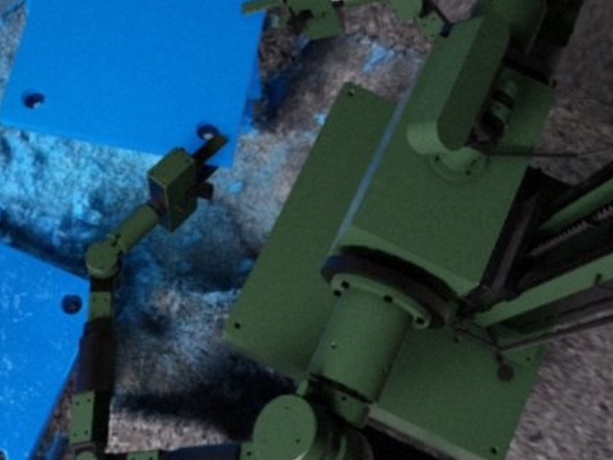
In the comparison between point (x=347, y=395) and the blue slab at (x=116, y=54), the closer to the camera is point (x=347, y=395).
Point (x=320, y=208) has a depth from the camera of 1.33 meters.
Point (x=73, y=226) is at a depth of 1.49 meters.
